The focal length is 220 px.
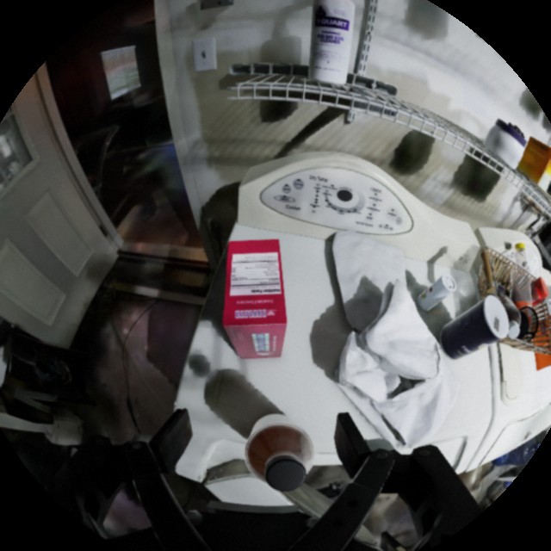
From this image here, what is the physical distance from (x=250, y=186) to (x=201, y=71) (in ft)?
1.429

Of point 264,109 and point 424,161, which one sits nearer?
point 264,109

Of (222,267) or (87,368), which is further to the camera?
(87,368)

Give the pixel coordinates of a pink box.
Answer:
[260,260]

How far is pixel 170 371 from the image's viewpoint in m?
1.099

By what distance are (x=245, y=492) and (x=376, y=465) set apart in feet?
1.133

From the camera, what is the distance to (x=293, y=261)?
44.1 centimetres

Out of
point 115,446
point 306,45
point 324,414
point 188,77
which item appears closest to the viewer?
point 115,446

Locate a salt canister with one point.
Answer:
[494,320]

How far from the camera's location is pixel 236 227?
0.482 metres

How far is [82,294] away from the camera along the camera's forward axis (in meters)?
1.020

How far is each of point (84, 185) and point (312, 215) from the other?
136.3 cm

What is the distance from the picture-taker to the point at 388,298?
316mm

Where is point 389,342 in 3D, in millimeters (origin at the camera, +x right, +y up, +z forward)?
(160, -94, 266)

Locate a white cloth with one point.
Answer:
(401, 382)

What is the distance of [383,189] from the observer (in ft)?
1.309

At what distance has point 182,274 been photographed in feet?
4.175

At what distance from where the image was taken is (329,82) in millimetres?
293

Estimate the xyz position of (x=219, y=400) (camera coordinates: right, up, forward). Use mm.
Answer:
(-86, -195, 291)

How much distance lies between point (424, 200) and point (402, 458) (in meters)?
0.905

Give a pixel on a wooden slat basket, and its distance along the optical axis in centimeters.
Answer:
(484, 291), 37.2 centimeters
